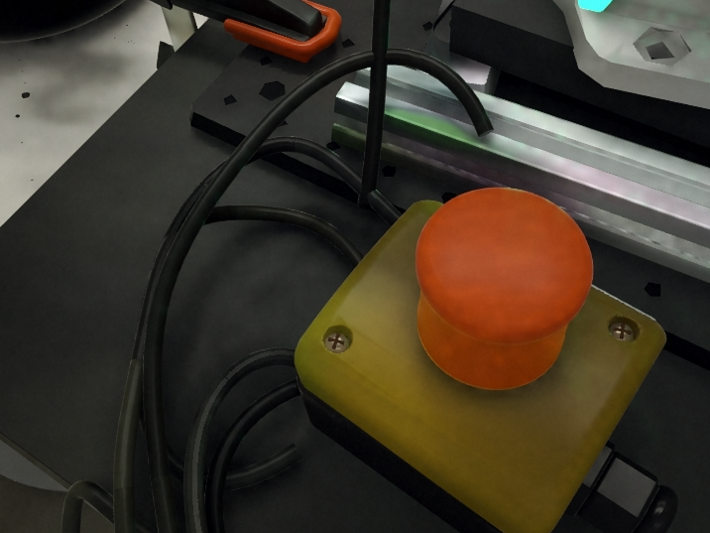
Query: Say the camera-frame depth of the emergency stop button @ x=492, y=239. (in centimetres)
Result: approximately 15.8 cm
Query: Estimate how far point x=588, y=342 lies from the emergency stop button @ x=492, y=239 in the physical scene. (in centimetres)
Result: approximately 5.1 cm
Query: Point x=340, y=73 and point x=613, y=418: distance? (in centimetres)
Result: approximately 14.1 cm
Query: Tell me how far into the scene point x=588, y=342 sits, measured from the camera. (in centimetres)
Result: approximately 18.9 cm
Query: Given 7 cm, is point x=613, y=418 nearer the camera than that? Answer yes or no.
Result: no
